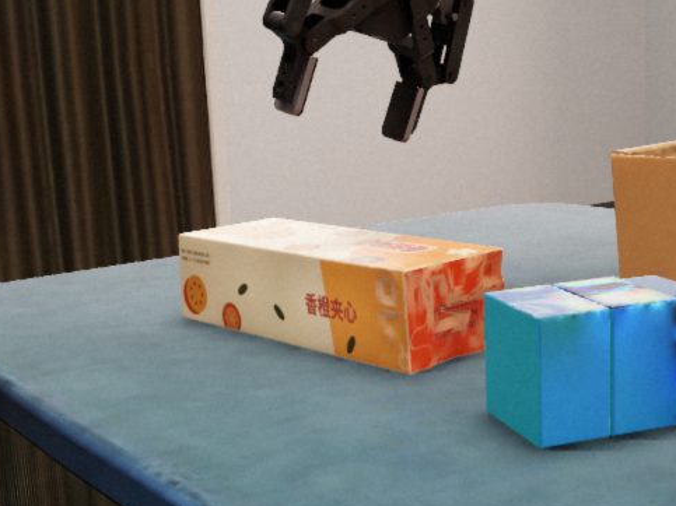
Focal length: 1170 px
The estimated depth of the spot at x=28, y=84 from the camera is 160.1 centimeters.
When the spot at x=196, y=207 and the blue box seen at x=587, y=338 are compared by distance to the camera, the closer is the blue box seen at x=587, y=338.
Going straight from the spot at x=28, y=84 to the blue box seen at x=587, y=338 covers 123.0 centimeters.
Of the spot at x=291, y=438 and the spot at x=561, y=276, the one with the larger depth is the spot at x=561, y=276.
